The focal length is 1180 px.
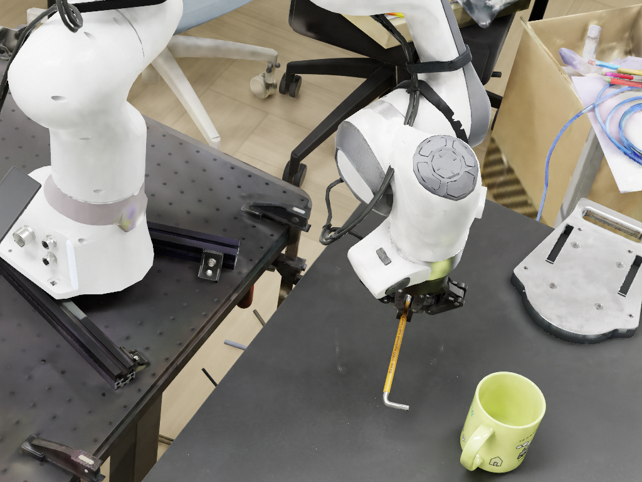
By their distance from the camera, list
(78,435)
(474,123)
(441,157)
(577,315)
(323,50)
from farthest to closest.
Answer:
(323,50), (577,315), (78,435), (474,123), (441,157)

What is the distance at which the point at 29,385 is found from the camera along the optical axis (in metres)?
1.418

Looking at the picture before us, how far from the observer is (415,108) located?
1248 mm

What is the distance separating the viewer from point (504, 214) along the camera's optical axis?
5.921 ft

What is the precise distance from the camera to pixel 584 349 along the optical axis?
64.07 inches

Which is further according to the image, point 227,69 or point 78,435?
point 227,69

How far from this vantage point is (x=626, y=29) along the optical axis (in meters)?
2.833

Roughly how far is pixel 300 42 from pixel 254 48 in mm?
355

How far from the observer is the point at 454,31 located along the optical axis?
4.037 ft

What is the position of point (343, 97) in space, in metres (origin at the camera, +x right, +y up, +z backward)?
(0.061, 0.390, -3.213)

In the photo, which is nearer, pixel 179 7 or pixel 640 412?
pixel 179 7

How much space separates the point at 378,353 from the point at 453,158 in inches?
17.58

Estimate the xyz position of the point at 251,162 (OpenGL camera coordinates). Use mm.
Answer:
(-176, 198, -2971)

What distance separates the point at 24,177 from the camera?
115.0 cm

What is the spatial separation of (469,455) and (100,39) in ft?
2.097

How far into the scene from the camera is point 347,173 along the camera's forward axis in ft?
4.194

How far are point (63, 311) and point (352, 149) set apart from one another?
1.497 ft
